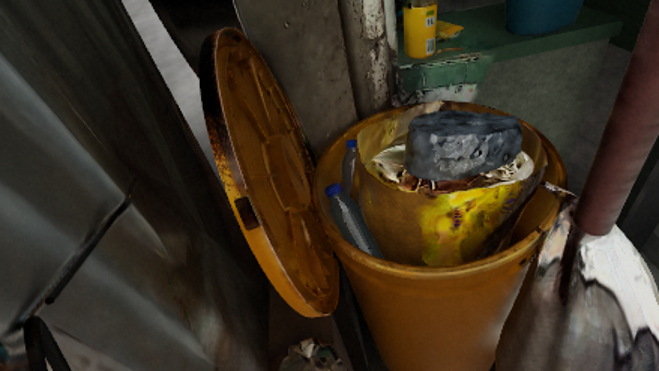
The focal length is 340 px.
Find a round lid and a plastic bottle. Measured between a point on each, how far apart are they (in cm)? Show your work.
Round lid: at (309, 271), depth ≈ 51.5 cm
Plastic bottle: at (421, 2), depth ≈ 85.1 cm
Offset in the image plane ≈ 61.9 cm
Depth offset = 85.1 − 51.5 = 33.6 cm
Total distance = √(offset in the image plane² + depth offset²) = √(61.9² + 33.6²) = 70.4 cm
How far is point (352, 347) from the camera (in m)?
0.752
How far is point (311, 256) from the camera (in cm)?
54.6
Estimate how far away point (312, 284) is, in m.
0.501
